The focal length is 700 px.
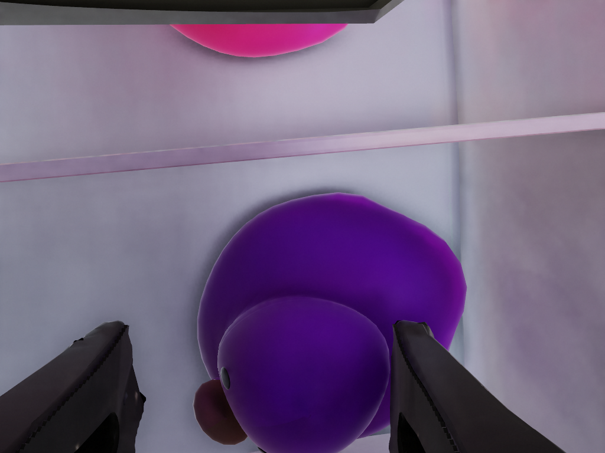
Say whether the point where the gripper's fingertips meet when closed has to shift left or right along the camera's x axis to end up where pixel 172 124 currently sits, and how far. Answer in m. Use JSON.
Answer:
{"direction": "left", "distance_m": 0.020}

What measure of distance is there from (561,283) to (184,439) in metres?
0.086

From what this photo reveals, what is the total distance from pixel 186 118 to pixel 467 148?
5.9 cm

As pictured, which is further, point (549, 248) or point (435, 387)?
point (549, 248)

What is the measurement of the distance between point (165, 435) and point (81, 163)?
9.3 centimetres

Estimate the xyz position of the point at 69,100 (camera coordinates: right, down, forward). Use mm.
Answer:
(-46, -25, 140)

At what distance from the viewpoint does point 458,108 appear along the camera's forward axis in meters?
0.150

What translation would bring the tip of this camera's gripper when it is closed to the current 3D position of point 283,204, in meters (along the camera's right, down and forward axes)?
(0.003, -0.024, 0.026)

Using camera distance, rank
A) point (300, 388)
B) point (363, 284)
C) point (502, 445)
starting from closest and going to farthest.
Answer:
point (502, 445)
point (300, 388)
point (363, 284)

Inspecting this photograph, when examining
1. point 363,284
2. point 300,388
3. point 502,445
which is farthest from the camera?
point 363,284

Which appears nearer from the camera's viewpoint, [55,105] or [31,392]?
[31,392]

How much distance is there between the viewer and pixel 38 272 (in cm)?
14.3

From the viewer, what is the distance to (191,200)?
0.146m

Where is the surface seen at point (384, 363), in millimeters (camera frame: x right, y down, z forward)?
(13, 21, 109)

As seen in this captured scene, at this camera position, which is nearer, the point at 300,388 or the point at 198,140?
the point at 300,388

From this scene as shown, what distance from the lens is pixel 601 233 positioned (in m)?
0.103

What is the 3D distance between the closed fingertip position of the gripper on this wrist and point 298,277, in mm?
20

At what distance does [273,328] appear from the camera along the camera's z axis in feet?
0.353

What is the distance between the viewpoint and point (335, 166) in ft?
0.487

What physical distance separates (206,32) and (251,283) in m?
0.045

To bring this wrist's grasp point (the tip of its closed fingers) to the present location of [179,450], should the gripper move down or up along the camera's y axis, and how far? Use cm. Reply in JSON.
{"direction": "down", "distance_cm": 2.9}

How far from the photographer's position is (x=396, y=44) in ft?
0.481

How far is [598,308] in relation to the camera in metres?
0.106

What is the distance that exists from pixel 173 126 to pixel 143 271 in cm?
3.1

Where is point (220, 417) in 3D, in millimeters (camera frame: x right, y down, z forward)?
(-13, 32, 115)

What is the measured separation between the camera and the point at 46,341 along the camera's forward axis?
0.478 ft
